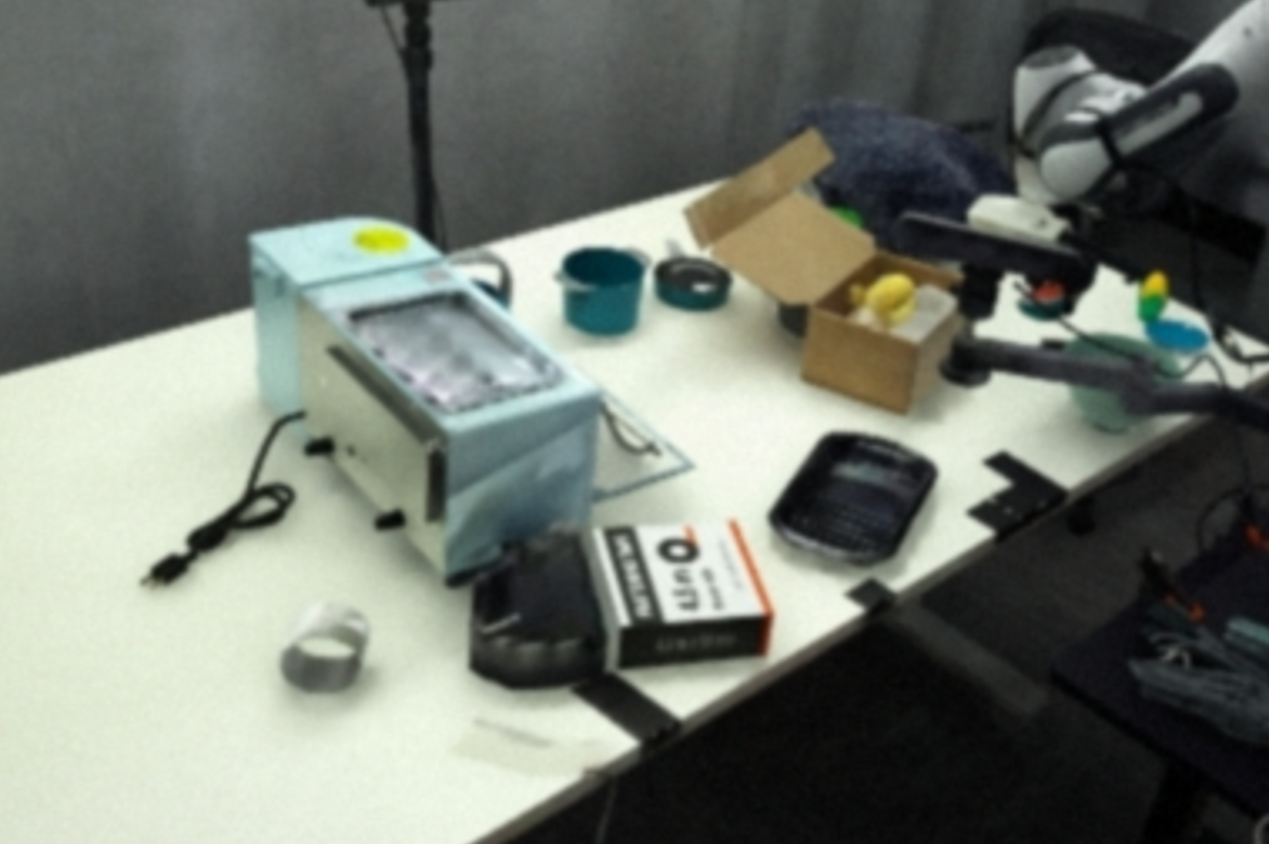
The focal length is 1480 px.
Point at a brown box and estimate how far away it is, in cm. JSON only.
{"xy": [785, 249], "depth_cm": 202.0}
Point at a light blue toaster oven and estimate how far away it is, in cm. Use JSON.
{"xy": [430, 460], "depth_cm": 142.9}
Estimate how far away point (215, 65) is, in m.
2.004
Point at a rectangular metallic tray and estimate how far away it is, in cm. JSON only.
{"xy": [440, 349], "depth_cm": 154.2}
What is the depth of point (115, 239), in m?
2.012
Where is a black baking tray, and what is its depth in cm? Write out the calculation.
Position in the image: (845, 473)
Edges: (797, 470), (910, 527)
Size in pixels = sqrt((910 - 797)**2 + (527 - 470)**2) = 127 px
Physical size ~ 15.6 cm
Depth = focal length * physical size / size in pixels = 1480 * 15.6 / 127 = 181.8 cm
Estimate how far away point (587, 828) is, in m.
2.294
